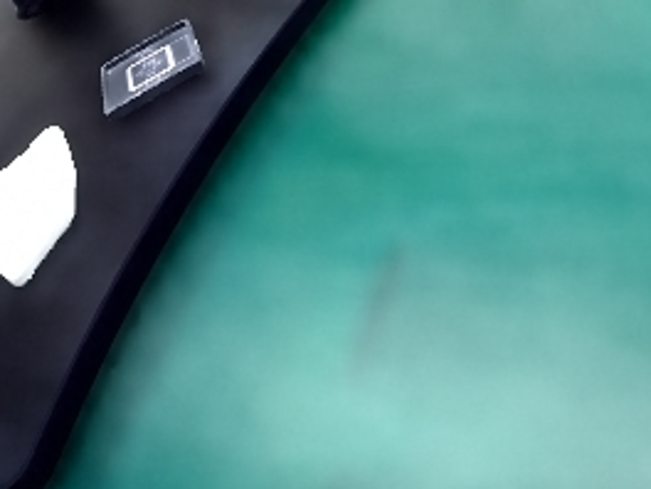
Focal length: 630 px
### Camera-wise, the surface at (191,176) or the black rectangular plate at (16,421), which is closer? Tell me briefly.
The black rectangular plate at (16,421), by the look of it.

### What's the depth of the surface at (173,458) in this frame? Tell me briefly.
That's 0.153 meters.

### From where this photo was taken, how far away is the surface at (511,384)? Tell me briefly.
I'd say 0.135 meters.

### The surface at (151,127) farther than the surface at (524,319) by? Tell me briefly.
0.068 meters, approximately.

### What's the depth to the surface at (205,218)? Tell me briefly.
Its depth is about 0.197 meters.

